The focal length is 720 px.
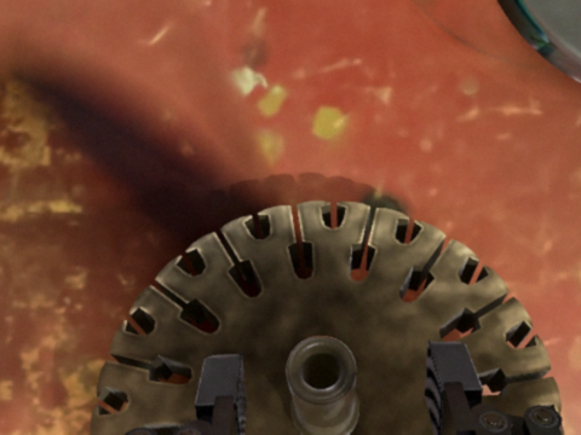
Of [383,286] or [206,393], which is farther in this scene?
[383,286]

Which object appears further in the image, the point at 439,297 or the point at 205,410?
the point at 439,297

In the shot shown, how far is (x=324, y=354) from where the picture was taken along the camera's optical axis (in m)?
0.165

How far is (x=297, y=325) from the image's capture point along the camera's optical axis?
0.211 metres

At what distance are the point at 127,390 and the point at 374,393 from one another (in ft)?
0.229

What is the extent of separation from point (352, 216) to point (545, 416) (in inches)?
3.84

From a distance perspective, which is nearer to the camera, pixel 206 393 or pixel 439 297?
pixel 206 393

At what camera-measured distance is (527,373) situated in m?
0.201

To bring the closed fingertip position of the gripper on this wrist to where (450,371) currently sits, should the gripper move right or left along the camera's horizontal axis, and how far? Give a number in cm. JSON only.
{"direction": "right", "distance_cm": 2.5}

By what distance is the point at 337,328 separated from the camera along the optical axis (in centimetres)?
21.0

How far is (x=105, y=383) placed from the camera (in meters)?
0.207

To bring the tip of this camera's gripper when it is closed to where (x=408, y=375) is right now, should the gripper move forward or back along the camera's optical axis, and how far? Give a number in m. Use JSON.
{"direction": "forward", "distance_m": 0.029}

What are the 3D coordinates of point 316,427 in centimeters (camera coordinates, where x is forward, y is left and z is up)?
(18.2, -0.7, -5.3)

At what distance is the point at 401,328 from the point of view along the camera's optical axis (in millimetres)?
209

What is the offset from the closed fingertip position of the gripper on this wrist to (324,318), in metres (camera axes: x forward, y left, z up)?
(0.038, 0.001, 0.007)

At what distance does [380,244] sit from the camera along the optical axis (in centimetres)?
22.1

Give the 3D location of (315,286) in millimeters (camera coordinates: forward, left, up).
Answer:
(216, -7, -21)

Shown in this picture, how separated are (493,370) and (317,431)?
5.4 centimetres

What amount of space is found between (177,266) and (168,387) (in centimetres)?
3.7

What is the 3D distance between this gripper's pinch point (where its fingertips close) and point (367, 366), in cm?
3.4

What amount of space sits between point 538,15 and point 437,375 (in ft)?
0.497

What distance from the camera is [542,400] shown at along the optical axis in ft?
0.646

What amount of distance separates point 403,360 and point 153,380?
0.073 meters

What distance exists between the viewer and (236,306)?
21.5 centimetres

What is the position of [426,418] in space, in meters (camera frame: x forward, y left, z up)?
(0.197, -0.038, -0.056)
